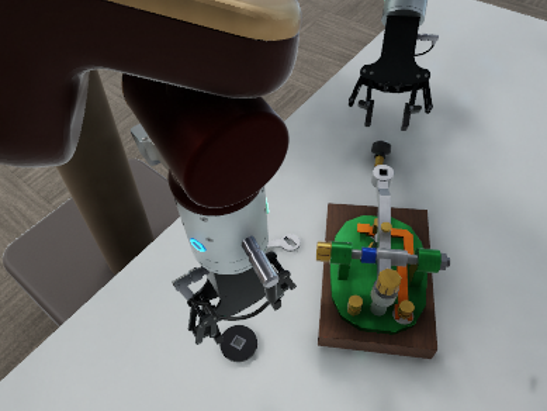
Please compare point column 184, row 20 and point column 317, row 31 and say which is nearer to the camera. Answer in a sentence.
Comparing point column 184, row 20 with point column 317, row 31, the nearer to the camera is point column 184, row 20.
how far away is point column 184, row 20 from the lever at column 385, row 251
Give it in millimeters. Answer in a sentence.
Point column 184, row 20 lies at a distance from the lever at column 385, row 251 of about 369 millimeters.
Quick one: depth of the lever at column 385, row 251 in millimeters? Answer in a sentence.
The z-distance from the camera to the lever at column 385, row 251 is 494 millimeters.
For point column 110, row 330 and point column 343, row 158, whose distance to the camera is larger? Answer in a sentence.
Between point column 110, row 330 and point column 343, row 158, the object deeper in the scene is point column 343, row 158.
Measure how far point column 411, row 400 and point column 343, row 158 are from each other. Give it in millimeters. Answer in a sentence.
A string stretched from point column 411, row 400 to point column 343, row 158 would measure 336 millimeters.
